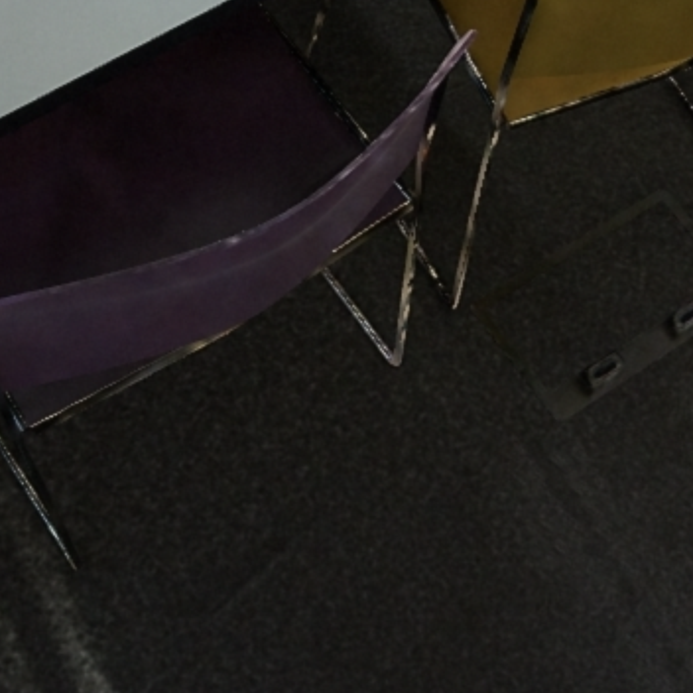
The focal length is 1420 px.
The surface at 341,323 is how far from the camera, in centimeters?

about 189 cm

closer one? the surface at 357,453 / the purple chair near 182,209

the purple chair near 182,209

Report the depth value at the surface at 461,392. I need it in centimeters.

about 186 cm

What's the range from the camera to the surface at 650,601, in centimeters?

about 177 cm

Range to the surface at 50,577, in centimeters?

about 173 cm

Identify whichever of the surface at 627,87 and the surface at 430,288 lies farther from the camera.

the surface at 430,288

